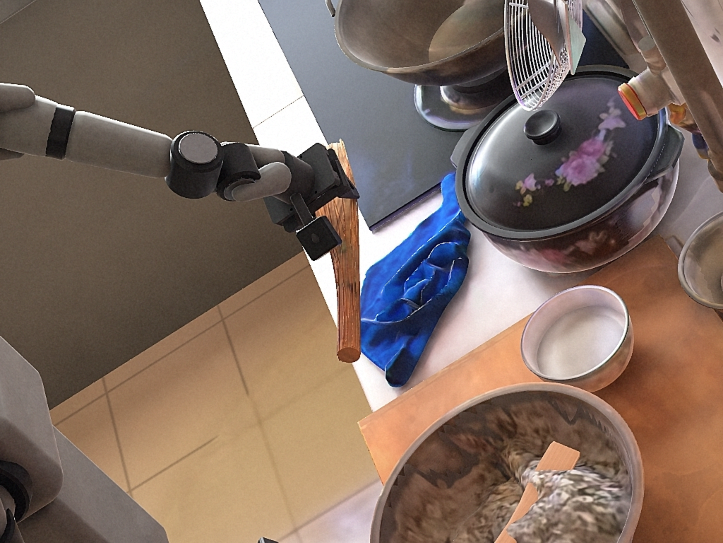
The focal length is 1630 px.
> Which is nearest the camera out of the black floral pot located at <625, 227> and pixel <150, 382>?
the black floral pot located at <625, 227>
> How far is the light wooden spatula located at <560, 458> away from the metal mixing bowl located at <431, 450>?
0.15 m
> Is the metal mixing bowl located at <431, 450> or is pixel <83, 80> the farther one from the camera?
pixel <83, 80>
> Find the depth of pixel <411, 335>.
2.08 m
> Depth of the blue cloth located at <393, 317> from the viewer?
2.11 m
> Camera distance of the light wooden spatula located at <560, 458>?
1.77 m
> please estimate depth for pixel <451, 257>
2.13 m
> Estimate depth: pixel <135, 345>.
3.54 m
